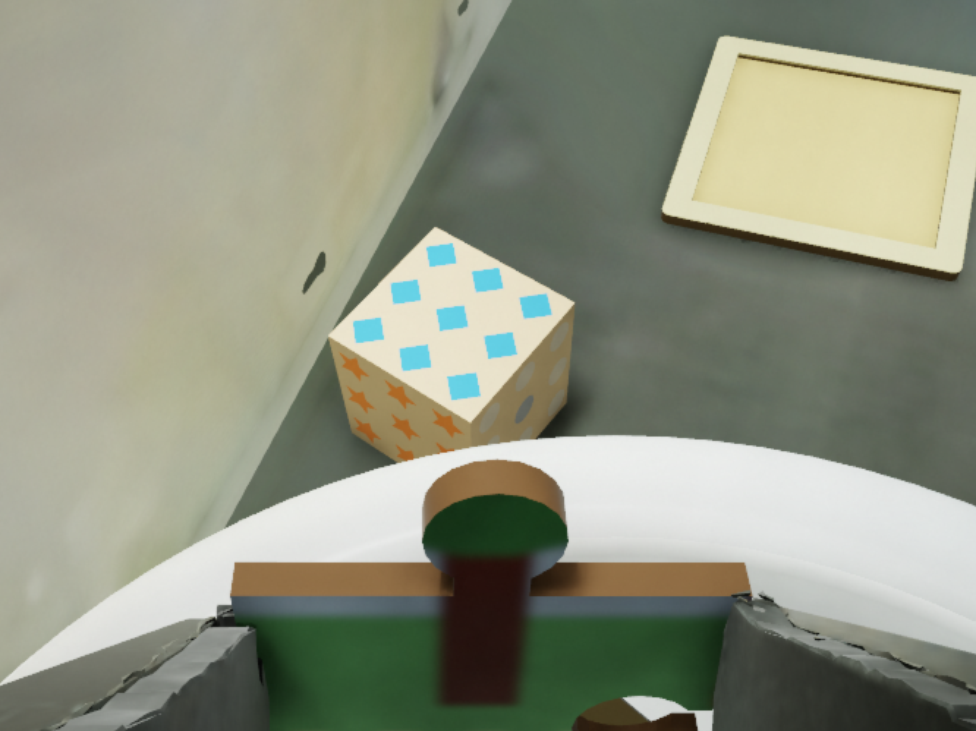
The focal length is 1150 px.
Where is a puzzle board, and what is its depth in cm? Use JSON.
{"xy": [838, 142], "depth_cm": 46.4}
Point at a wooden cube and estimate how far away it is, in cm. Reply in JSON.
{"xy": [403, 366], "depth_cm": 35.2}
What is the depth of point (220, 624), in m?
0.070
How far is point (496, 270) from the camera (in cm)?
37.1
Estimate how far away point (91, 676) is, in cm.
5.1
